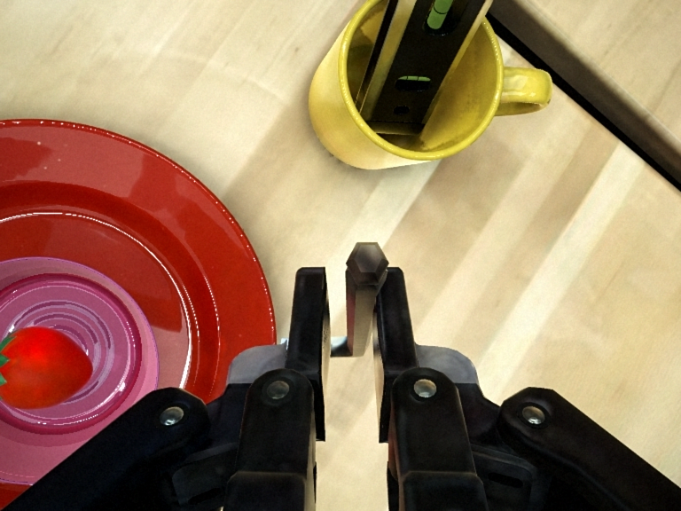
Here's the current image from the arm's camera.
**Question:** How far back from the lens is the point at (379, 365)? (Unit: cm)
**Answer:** 12.6

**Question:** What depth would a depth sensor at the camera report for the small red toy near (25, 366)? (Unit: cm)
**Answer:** 31.8

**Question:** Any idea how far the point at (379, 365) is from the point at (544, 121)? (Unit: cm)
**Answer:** 35.6

